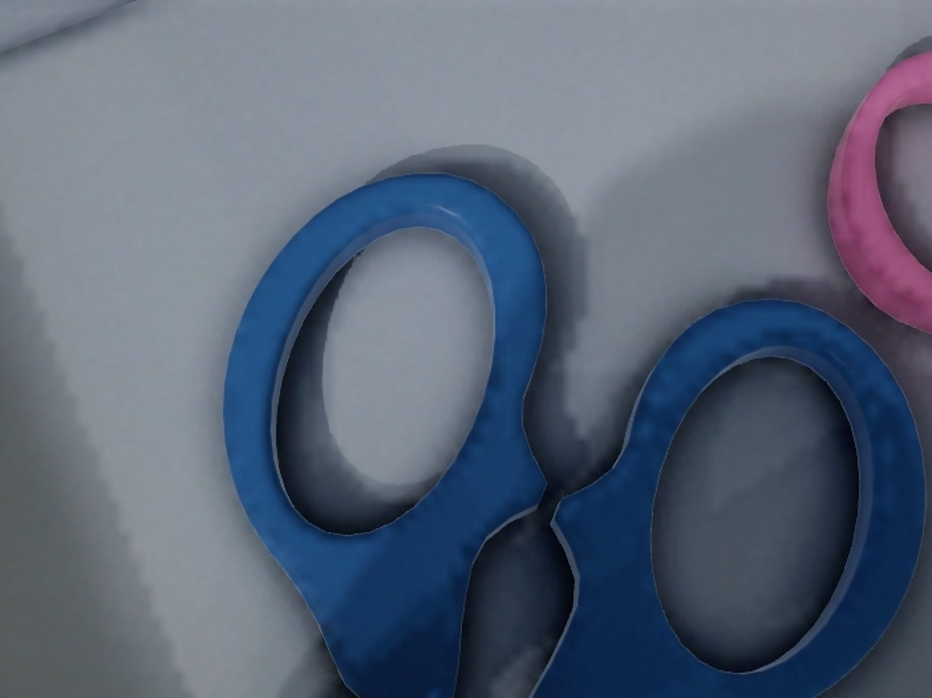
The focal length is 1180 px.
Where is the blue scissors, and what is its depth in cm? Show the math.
Position in the image: (405, 660)
Endpoints: (287, 574), (880, 357)
Size in pixels = sqrt((880 - 287)^2 + (574 - 357)^2) = 631 px
Real size ≈ 6.6 cm
Depth = focal length * real size / size in pixels = 1180 * 6.6 / 631 = 12.3 cm
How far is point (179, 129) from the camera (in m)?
0.139
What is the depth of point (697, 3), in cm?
14.2
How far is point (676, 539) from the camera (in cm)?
12.7
